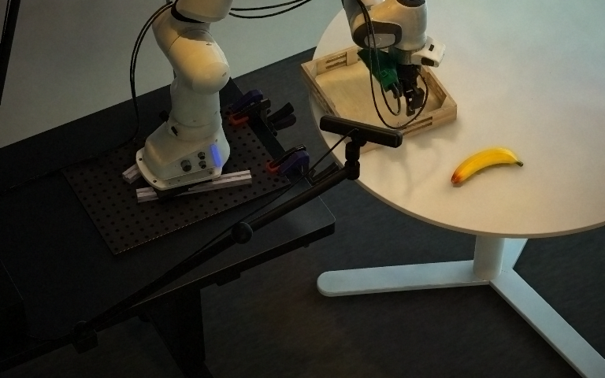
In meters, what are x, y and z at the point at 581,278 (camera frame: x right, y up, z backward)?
(0.782, -0.250, -5.219)

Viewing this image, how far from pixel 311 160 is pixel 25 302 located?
156.8cm

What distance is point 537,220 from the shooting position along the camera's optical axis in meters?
4.362

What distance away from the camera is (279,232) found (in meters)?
4.282

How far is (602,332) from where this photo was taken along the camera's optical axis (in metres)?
5.089

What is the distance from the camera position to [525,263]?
525.9cm

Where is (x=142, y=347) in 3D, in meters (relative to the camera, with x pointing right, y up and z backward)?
(-0.437, -0.432, -5.078)

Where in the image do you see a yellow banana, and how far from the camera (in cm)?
[461, 173], 442.4 cm

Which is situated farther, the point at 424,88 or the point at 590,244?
the point at 590,244

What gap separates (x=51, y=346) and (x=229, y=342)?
1.059m

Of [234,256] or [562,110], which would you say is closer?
[234,256]

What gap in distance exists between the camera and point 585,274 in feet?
17.153

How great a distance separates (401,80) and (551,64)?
508 mm

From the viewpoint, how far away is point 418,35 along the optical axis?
167.95 inches

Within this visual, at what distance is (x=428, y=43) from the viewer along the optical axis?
4325 mm

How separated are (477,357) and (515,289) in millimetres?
246

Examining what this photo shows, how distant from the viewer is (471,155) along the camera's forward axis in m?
4.507

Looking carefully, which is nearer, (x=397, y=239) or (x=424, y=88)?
(x=424, y=88)
